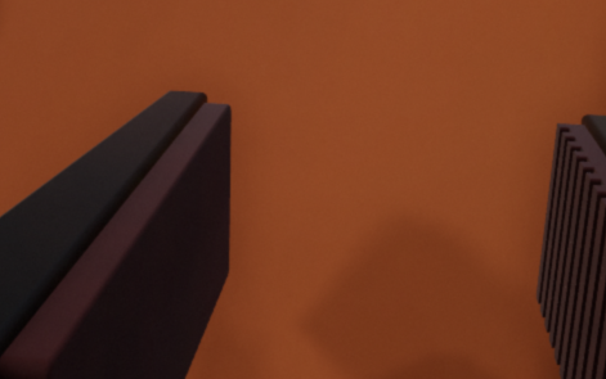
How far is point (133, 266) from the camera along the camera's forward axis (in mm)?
79

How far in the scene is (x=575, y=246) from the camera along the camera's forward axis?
0.350ft

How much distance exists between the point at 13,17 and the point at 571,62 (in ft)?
0.27

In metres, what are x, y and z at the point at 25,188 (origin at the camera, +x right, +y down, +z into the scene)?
(-0.040, 0.000, 0.155)

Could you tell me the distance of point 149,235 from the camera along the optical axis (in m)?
0.09

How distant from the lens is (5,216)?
0.266 ft

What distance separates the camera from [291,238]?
0.15 metres

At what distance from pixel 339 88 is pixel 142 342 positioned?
0.258ft

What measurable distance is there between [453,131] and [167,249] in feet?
0.23

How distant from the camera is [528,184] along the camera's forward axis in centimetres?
15.0

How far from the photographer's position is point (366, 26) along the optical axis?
158mm

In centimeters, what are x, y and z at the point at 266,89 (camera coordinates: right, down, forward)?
(-0.5, -1.4, 15.6)

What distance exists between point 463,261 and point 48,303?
8.8cm

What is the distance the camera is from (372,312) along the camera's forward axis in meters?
0.15

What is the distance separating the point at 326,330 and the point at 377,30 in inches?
1.75

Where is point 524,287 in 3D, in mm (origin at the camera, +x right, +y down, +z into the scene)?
(30, 13, 146)

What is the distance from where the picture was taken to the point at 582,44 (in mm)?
155

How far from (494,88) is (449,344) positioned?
0.04 meters
